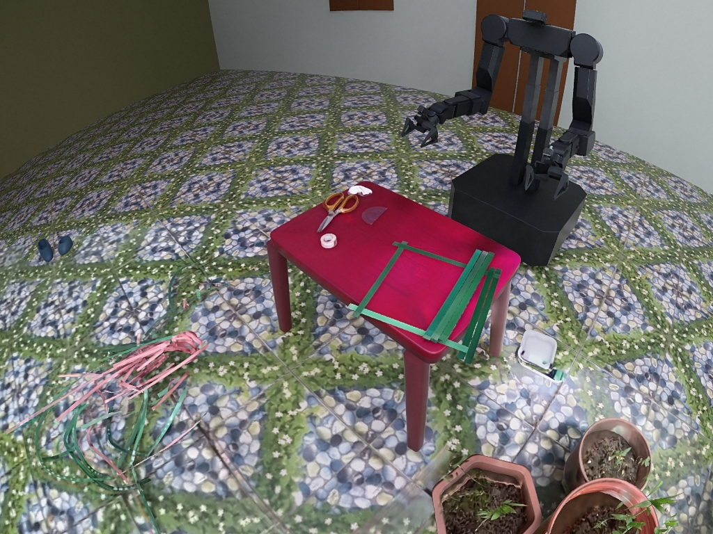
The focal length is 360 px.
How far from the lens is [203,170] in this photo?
8.364 ft

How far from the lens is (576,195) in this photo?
161.5 cm

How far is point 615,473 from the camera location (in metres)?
0.757

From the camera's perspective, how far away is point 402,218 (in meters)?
1.084

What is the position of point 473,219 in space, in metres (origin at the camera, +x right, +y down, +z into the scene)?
(0.574, -0.235, 1.686)

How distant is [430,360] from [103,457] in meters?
1.196

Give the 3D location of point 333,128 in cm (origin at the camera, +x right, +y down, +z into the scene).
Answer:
(-19.6, -119.8, 294.0)

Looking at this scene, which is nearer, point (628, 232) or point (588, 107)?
point (588, 107)

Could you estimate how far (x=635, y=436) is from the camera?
0.797 m

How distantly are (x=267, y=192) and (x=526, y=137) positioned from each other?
1558 millimetres

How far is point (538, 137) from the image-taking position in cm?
143.8

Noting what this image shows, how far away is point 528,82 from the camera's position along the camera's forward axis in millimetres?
1327

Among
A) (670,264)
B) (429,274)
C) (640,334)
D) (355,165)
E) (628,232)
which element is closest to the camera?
(429,274)

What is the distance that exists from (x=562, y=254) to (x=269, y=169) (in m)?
1.978

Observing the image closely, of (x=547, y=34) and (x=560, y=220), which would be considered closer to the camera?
(x=547, y=34)

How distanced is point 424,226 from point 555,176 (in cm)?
46.0

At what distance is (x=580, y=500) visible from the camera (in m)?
0.676
